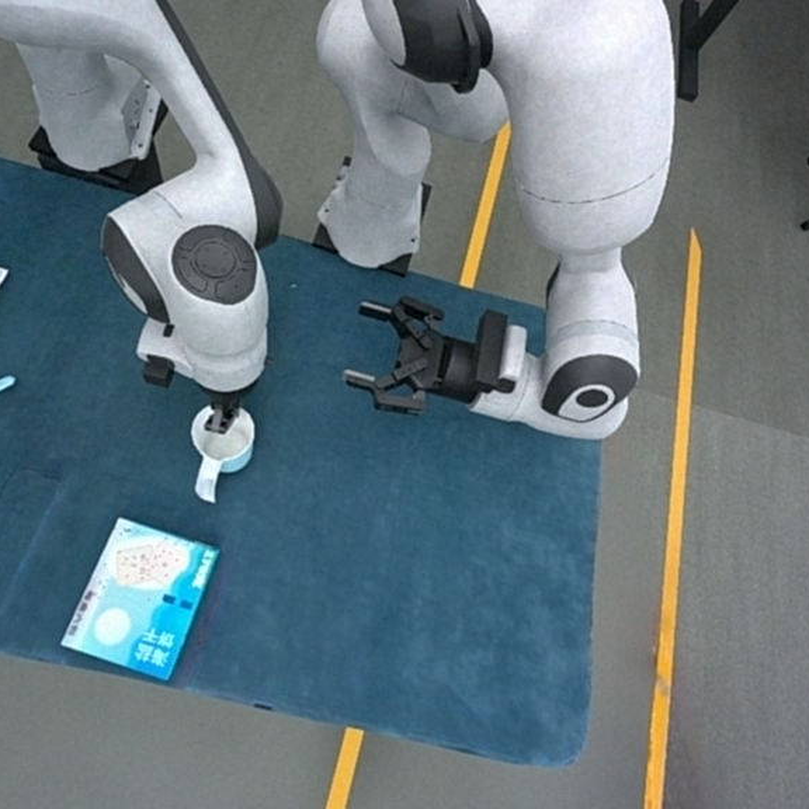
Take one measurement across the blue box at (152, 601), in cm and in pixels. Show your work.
Real size ≈ 13.8 cm
Edge pixels: (91, 577), (193, 617)
Size in the image = √((193 − 91)² + (617 − 577)²) = 110 px
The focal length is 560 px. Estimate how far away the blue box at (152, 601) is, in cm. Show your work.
Depth = focal length × real size / size in the image = 560 × 13.8 / 110 = 70.3 cm
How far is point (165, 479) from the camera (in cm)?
81.6
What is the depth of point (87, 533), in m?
0.78
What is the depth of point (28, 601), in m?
0.74
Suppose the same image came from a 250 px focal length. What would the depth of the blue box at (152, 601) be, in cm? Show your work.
Depth = focal length × real size / size in the image = 250 × 13.8 / 110 = 31.4 cm
